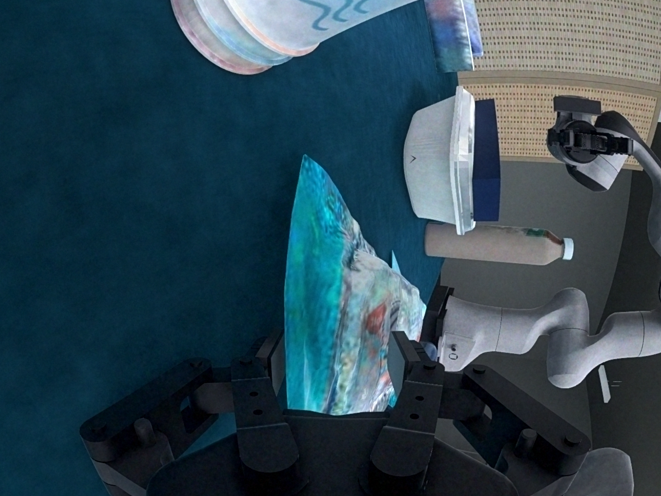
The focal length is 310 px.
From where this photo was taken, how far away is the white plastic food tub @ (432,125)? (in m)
about 0.312 meters
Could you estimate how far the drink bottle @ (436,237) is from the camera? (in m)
about 0.428 meters
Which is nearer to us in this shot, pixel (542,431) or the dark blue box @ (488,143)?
pixel (542,431)
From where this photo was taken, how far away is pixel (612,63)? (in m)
about 0.688 meters
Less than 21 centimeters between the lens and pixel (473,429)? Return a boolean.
true
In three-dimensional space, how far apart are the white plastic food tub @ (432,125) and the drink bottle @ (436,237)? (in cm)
about 17.3 centimeters
